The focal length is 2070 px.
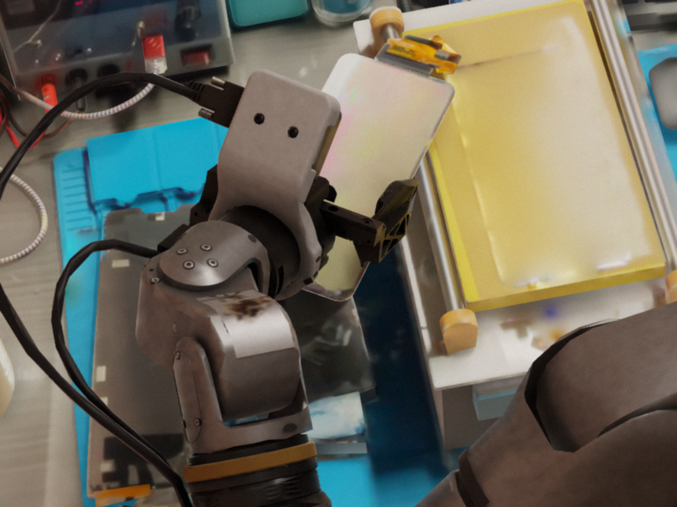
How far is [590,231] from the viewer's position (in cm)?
116.3

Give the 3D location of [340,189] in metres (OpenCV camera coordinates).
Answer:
(0.001, -0.036, 1.156)

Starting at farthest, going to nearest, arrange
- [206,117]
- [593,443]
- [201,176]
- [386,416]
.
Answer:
[201,176] > [386,416] > [206,117] > [593,443]

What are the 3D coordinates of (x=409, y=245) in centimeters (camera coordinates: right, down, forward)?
(4.1, -0.4, 119.6)

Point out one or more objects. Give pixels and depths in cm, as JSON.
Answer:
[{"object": "white spiral cable", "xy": [14, 179], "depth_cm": 135.1}, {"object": "red plug", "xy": [158, 53], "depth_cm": 133.3}]

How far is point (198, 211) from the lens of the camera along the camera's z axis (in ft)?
3.656

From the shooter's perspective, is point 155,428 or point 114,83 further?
point 155,428

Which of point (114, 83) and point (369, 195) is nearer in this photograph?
point (114, 83)

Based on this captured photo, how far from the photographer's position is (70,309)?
1.297m

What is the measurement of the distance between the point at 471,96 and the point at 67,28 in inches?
10.96

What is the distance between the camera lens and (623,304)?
1167 millimetres

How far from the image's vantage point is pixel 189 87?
1.070 metres

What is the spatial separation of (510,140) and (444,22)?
0.381 feet

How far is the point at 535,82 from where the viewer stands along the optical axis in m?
1.219

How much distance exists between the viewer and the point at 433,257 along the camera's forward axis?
119.1cm

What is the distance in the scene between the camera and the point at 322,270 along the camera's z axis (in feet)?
3.709

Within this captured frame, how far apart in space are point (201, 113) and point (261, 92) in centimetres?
3.9

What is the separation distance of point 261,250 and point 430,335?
0.171m
